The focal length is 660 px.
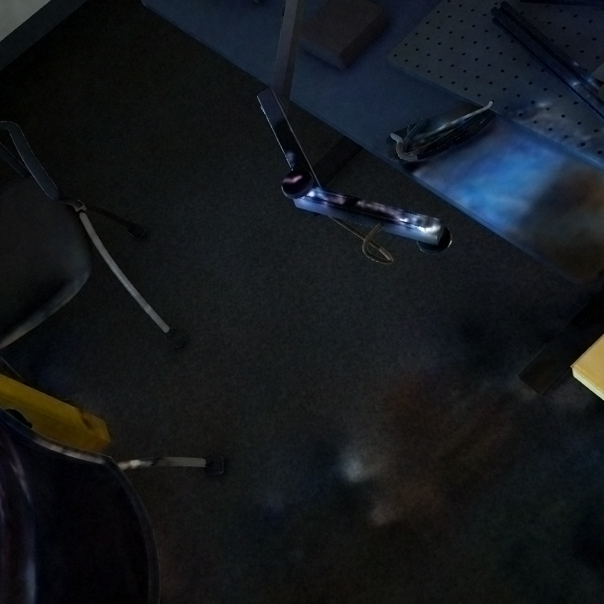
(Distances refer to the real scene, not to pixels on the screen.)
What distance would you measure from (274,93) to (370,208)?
0.261 meters

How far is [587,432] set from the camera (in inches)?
57.02

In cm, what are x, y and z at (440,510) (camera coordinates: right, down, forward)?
(31.3, 47.4, 149.6)

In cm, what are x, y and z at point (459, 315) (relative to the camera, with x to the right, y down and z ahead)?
(40.3, 3.5, 168.5)

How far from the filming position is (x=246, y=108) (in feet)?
7.682

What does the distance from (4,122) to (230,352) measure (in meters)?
0.852

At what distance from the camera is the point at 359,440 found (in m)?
1.642

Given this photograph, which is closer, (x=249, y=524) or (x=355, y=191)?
(x=249, y=524)

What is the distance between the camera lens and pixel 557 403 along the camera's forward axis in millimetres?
1499

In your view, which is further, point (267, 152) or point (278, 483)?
point (267, 152)

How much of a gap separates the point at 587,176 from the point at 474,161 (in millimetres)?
152

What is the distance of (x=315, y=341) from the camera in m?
1.816

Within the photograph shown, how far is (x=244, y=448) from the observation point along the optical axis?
1.756 meters

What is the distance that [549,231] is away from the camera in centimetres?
83.7

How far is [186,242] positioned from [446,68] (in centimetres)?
131.5

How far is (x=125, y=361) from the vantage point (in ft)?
6.722

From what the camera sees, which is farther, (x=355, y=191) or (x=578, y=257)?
(x=355, y=191)
